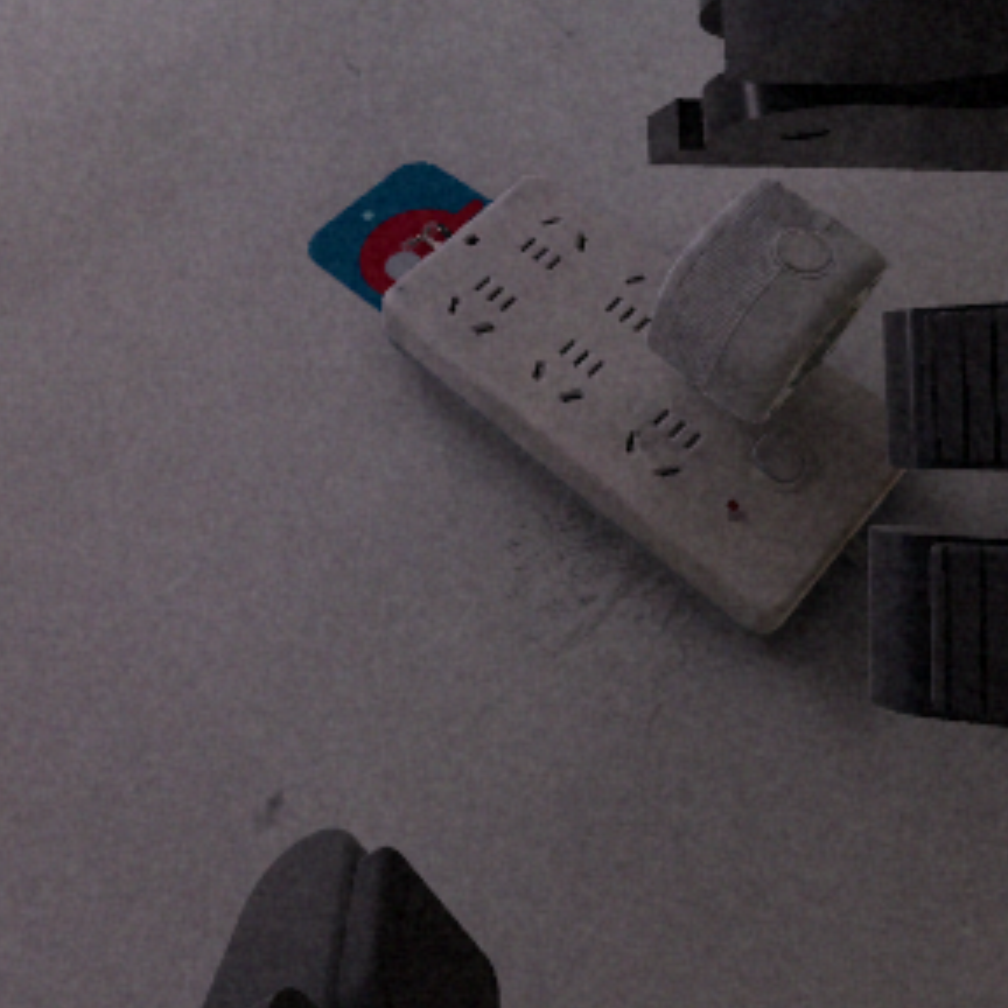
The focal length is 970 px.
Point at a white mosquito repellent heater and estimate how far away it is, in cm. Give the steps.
Position in the image: (799, 299)
Endpoints: (693, 391), (823, 210)
Apparent size = √((823 − 693)² + (391 − 210)²) = 223 px
Actual size ≈ 6.5 cm
Depth = focal length × actual size / apparent size = 970 × 6.5 / 223 = 28.3 cm
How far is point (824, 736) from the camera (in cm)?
29.6
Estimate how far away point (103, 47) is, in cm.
51.5
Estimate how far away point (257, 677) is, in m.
0.321
